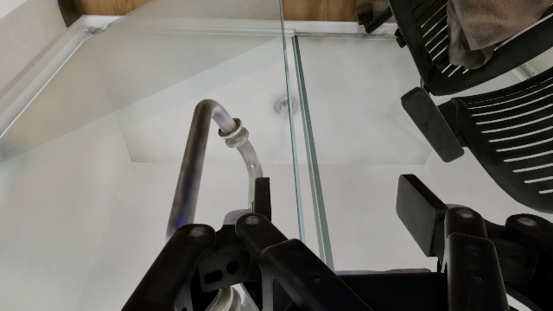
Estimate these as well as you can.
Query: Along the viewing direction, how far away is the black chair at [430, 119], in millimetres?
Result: 680 mm
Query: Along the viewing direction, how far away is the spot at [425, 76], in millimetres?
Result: 872 mm
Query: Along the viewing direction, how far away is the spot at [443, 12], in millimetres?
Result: 788 mm
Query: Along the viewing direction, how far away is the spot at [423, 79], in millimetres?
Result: 883 mm
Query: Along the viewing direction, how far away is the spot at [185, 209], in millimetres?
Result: 250 mm
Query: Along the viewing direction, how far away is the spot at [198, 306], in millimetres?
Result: 112 mm
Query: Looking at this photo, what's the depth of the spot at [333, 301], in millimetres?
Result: 78 mm
